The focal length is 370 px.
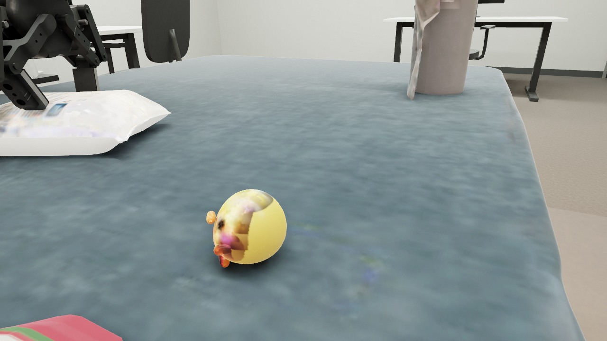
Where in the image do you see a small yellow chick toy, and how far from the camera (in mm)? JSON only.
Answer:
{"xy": [244, 222], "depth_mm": 164}

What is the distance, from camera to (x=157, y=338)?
0.141 meters

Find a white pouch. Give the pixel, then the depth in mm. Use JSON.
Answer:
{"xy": [114, 112], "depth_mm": 328}

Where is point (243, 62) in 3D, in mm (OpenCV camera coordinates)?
(-144, -258, 871)

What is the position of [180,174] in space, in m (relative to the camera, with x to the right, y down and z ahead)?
(-0.094, 0.003, 0.282)

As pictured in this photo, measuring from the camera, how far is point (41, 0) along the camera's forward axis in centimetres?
31.4

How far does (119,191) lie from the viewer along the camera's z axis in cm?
25.8

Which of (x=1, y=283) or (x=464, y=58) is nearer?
(x=1, y=283)

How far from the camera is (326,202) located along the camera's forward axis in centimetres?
23.8

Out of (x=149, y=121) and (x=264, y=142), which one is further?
(x=149, y=121)

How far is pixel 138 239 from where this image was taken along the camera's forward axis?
7.97 inches

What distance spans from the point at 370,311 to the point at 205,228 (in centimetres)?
10.7

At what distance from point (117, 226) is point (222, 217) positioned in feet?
0.281

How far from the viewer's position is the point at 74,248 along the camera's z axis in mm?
196

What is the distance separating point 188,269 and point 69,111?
224 mm

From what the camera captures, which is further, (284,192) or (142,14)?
(142,14)

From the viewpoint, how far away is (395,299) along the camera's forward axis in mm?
159

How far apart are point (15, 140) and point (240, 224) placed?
10.45 inches

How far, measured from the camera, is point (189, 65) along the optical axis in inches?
33.08
